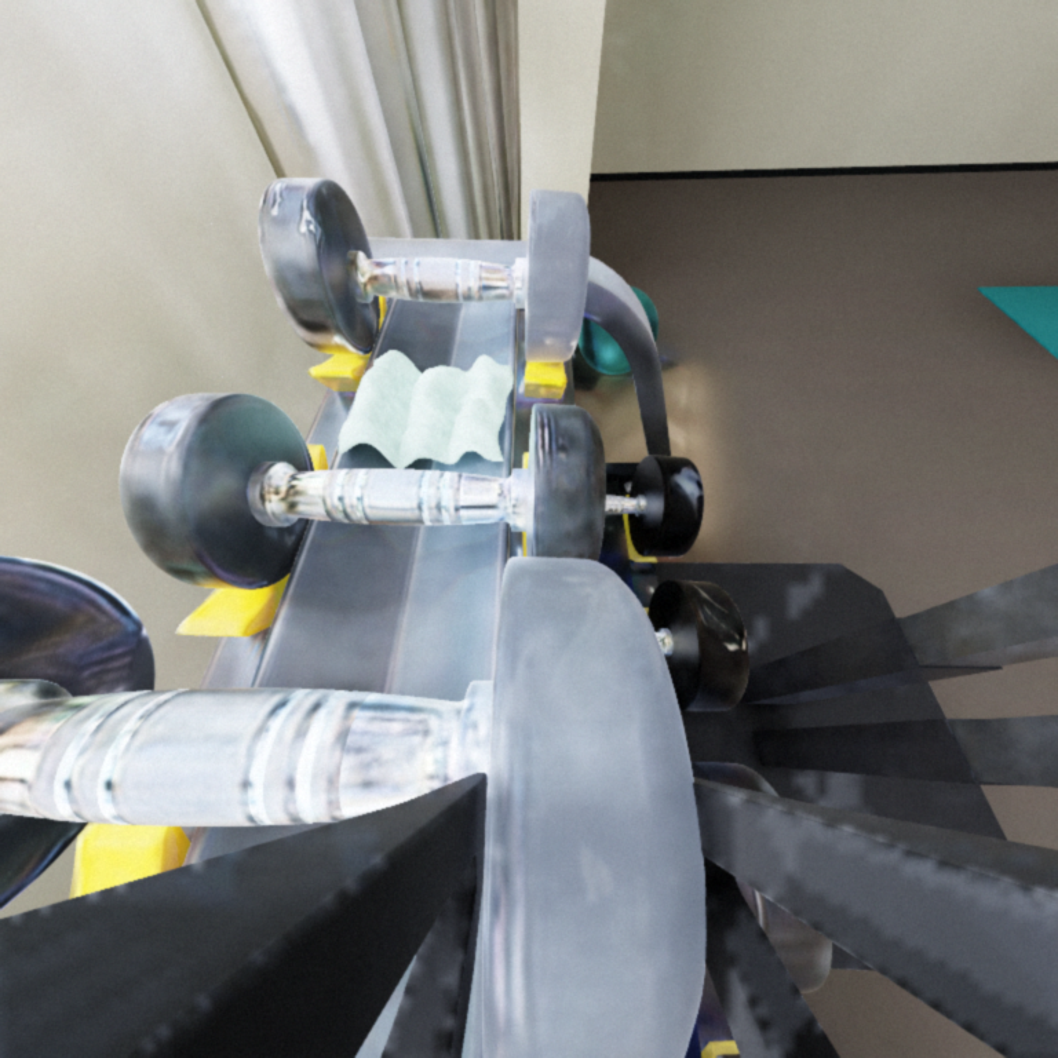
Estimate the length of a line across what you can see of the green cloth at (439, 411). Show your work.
Actual size ≈ 11.1 cm
Opposite edges: (352, 406), (503, 415)
Size in the image = √((503 − 352)² + (415 − 406)²) = 151 px
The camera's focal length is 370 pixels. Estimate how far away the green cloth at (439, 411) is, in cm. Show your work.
Depth = focal length × actual size / size in the image = 370 × 11.1 / 151 = 27.2 cm
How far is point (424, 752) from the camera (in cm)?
9.3
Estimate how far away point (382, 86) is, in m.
0.599
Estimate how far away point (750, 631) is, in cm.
72.5
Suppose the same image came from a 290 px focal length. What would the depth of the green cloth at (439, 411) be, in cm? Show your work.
Depth = focal length × actual size / size in the image = 290 × 11.1 / 151 = 21.3 cm
